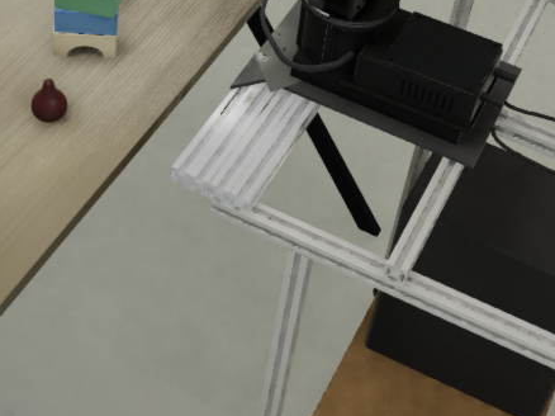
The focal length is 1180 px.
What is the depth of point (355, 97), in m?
1.147
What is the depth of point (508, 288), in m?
1.407
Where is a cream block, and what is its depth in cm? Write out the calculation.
Pixel: (63, 46)
Endpoints: (53, 38), (116, 40)
Size in the image = sqrt((116 - 53)**2 + (40 - 38)**2) = 63 px
True size ~ 5.9 cm
Distance from the camera = focal length * true size / size in the image = 1180 * 5.9 / 63 = 110.5 cm
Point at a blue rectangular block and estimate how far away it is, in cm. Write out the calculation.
Pixel: (86, 27)
Endpoints: (54, 21), (117, 21)
Size in the image = 117 - 54 = 63 px
True size ~ 5.9 cm
Distance from the camera = focal length * true size / size in the image = 1180 * 5.9 / 63 = 110.5 cm
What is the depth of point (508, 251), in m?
1.374
